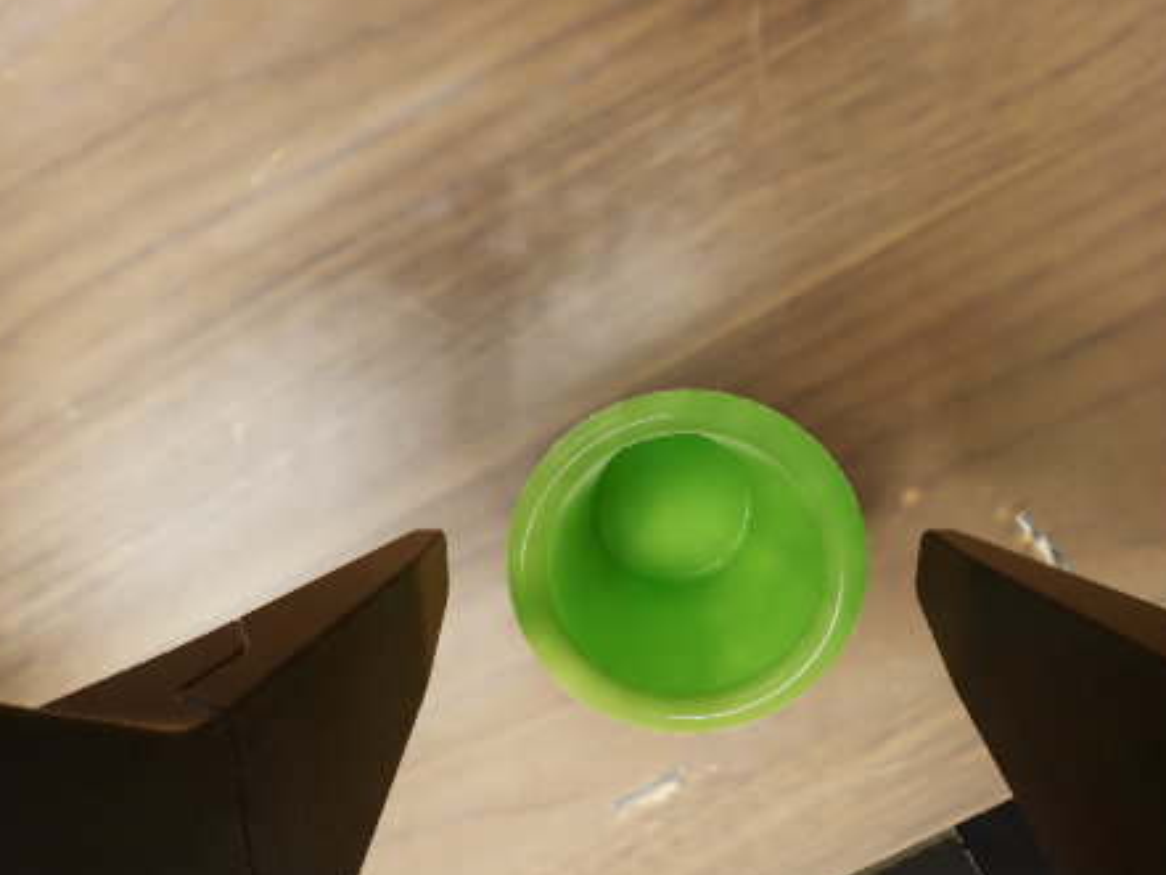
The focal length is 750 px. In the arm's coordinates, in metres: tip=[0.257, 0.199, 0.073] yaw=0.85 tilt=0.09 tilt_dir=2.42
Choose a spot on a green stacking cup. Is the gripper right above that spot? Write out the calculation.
Green stacking cup: pixel (686, 574)
Going straight down, the gripper lands at: (669, 504)
Gap right in the image ≈ 0.003 m
Gap up in the image ≈ -0.013 m
Image right, in the arm's axes = (cos(yaw), sin(yaw)) = (cos(0.85), sin(0.85)) = (0.660, 0.751)
Image up, in the arm's axes = (-sin(yaw), cos(yaw)) = (-0.751, 0.660)
Move = gap right × image right + gap up × image up = 0.003 × (0.660, 0.751) + (-0.013) × (-0.751, 0.660) = (0.012, -0.006) m
New position = tip + move = (0.257, 0.199) + (0.012, -0.006) = (0.269, 0.193) m
Length of the move = √(0.012² + (-0.006)²) = 0.013 m
Lined up (within 0.02 m)? 0.013 < 0.02, so yes
